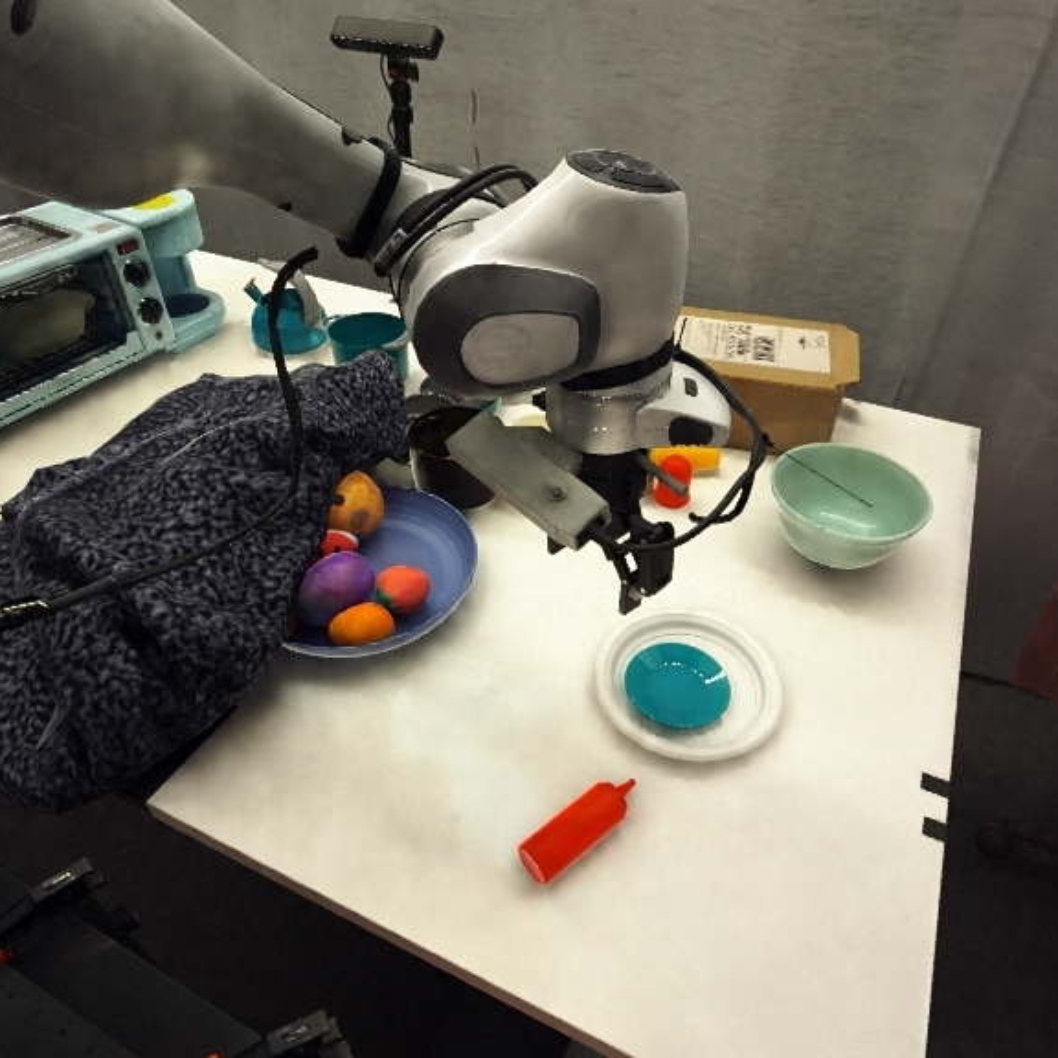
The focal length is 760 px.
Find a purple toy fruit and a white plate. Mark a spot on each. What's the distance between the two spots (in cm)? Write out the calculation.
Purple toy fruit: pixel (342, 577), depth ~ 72.9 cm
White plate: pixel (765, 700), depth ~ 69.7 cm
Gap in the image plane ~ 41.2 cm
Depth gap = 72.9 - 69.7 = 3.2 cm
Straight-line distance = sqrt(gap in the image plane**2 + depth gap**2) = sqrt(41.2**2 + 3.2**2) = 41.3 cm
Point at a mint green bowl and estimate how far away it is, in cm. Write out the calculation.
Pixel: (827, 517)
Opposite edges: (778, 517), (925, 486)
Size in pixels = sqrt((925 - 778)**2 + (517 - 486)**2) = 150 px
Actual size ~ 16.3 cm
Distance from the camera = focal length * actual size / size in pixels = 760 * 16.3 / 150 = 82.6 cm
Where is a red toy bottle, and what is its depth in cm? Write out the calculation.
Pixel: (572, 829)
Opposite edges: (527, 869), (633, 780)
Size in pixels = sqrt((633 - 527)**2 + (869 - 780)**2) = 138 px
Actual size ~ 11.0 cm
Distance from the camera = focal length * actual size / size in pixels = 760 * 11.0 / 138 = 60.6 cm
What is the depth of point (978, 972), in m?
1.25
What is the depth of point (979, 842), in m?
1.37
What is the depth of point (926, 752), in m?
0.67
